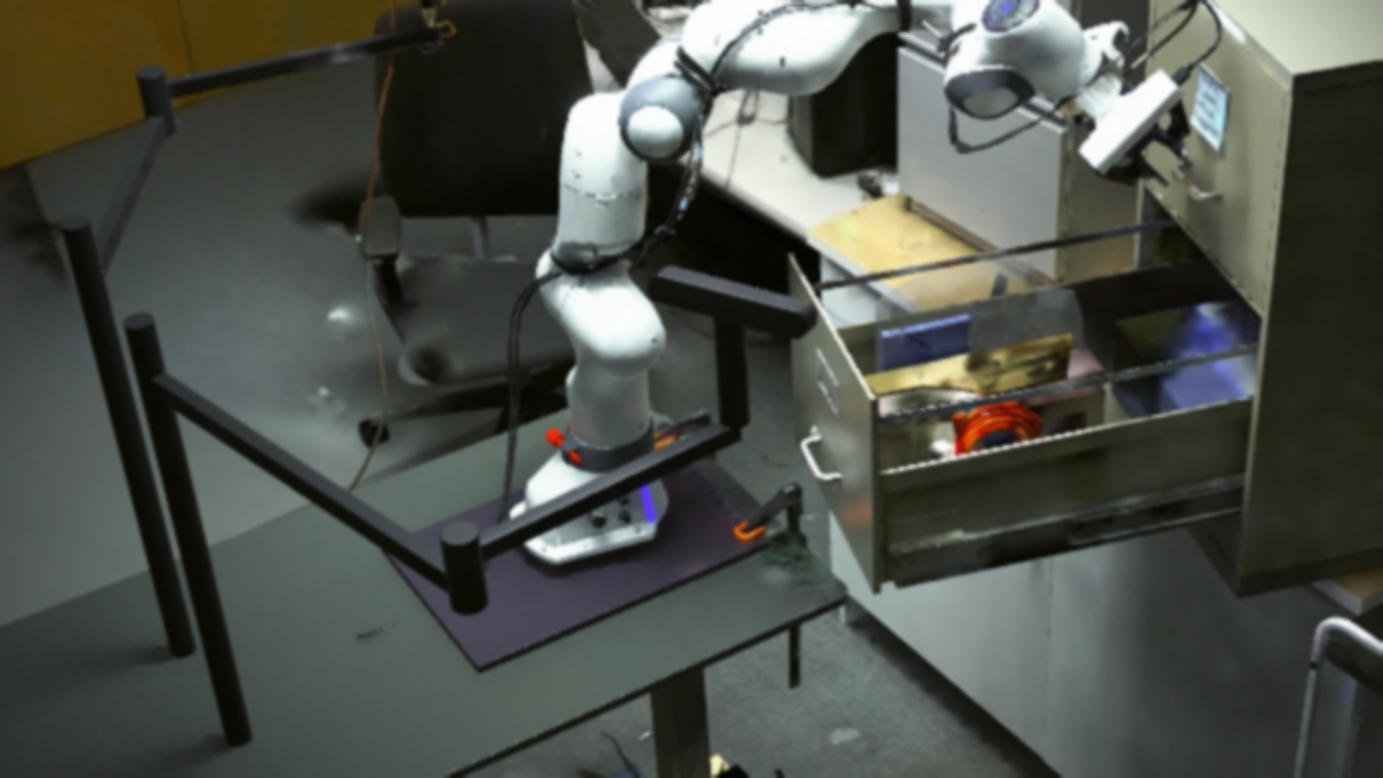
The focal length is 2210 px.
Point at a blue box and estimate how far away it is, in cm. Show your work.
Pixel: (908, 340)
Endpoints: (879, 352), (970, 333)
Apparent span = sqrt((970 - 879)**2 + (352 - 333)**2) = 93 px
True span ~ 12.7 cm
Distance from the camera = focal length * true span / apparent span = 2210 * 12.7 / 93 = 301.8 cm
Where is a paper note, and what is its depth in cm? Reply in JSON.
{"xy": [1215, 104], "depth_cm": 268.7}
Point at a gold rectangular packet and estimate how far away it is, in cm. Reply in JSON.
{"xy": [1038, 359], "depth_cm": 295.2}
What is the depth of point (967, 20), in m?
2.651
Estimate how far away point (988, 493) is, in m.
2.742
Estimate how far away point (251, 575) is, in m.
3.088
